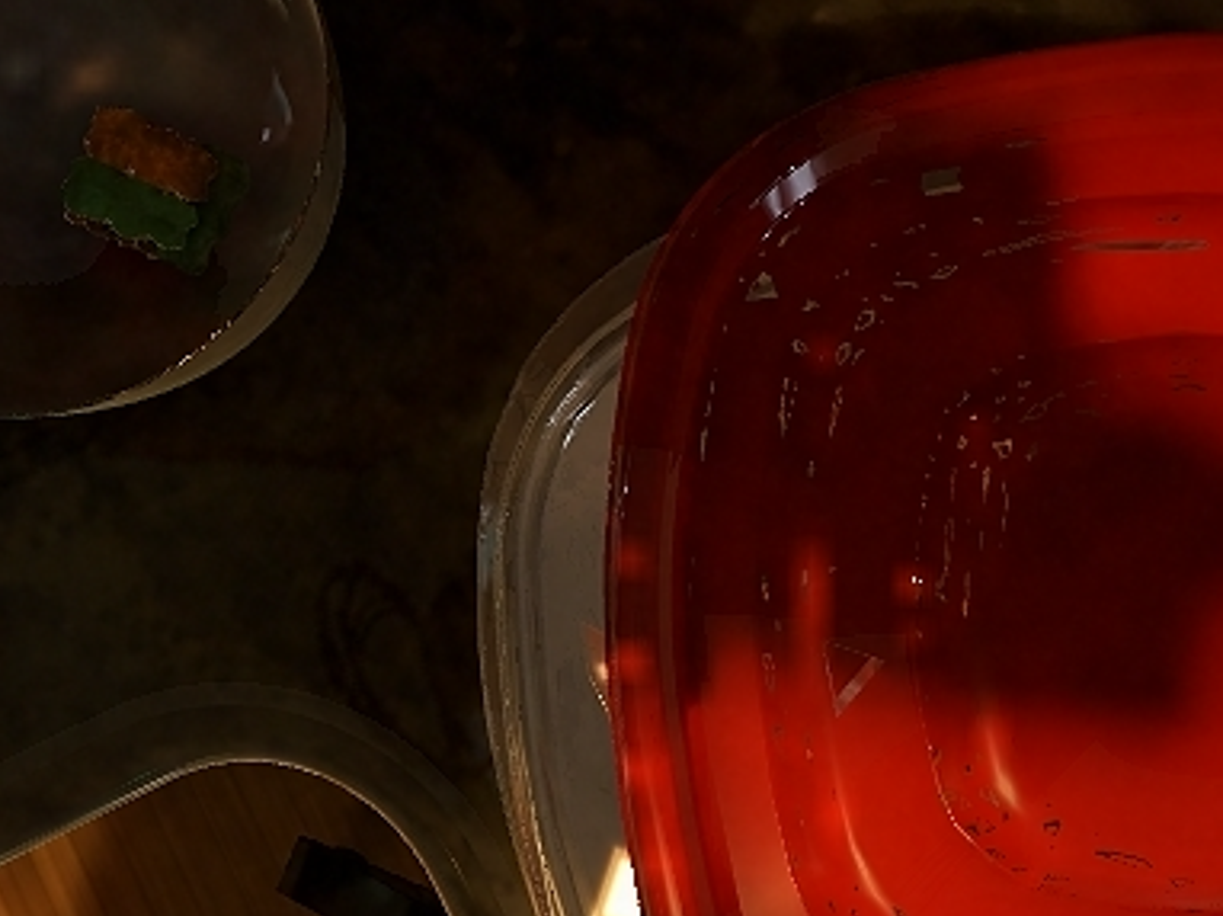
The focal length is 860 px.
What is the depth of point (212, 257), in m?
0.221
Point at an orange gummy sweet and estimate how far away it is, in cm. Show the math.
Position in the image: (193, 168)
Opposite edges: (92, 126), (211, 179)
Apparent size = sqrt((211 - 92)**2 + (179 - 126)**2) = 130 px
Physical size ~ 2.9 cm
Depth = focal length * physical size / apparent size = 860 * 2.9 / 130 = 19.2 cm
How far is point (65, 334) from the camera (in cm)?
20.7
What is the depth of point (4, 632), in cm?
22.0
